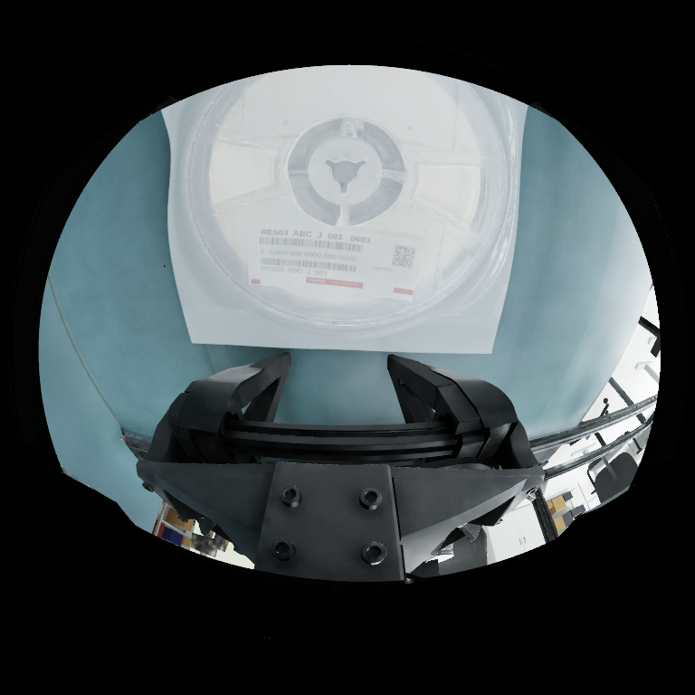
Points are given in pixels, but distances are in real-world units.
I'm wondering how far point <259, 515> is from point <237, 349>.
14.5cm
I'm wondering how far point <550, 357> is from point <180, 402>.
27.7cm
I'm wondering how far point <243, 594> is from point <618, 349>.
39.3cm
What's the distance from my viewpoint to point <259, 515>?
4.3cm
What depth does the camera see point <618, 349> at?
17.5cm
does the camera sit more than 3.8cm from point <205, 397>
yes
